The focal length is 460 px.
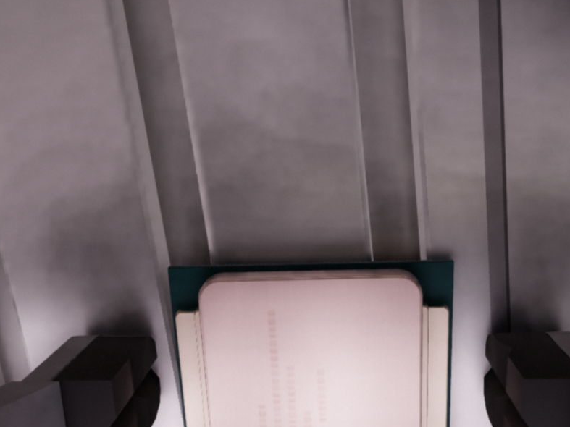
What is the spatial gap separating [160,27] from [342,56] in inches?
1.39

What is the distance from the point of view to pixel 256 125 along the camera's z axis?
8.1 cm

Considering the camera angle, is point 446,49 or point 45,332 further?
point 45,332

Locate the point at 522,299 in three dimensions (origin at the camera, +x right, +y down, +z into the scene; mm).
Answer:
(44, 16, 84)

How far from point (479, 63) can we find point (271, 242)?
4.8 cm

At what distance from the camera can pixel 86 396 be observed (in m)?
0.077

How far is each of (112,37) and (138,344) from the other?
54mm

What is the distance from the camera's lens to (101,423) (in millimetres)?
78

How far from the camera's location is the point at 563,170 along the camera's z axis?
0.255 ft

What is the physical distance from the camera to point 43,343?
0.315 feet

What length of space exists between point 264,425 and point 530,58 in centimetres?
8.1

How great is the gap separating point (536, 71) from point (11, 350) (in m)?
0.119

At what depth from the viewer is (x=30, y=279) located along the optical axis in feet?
0.305

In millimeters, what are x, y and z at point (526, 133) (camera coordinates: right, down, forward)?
(42, -14, 77)

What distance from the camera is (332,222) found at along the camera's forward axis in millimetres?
84

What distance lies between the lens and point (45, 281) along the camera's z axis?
0.304 feet

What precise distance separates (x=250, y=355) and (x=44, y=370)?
0.110 feet

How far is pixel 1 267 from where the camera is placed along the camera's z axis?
0.334 feet

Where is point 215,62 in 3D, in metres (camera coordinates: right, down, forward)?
(-0.012, -0.026, 0.079)
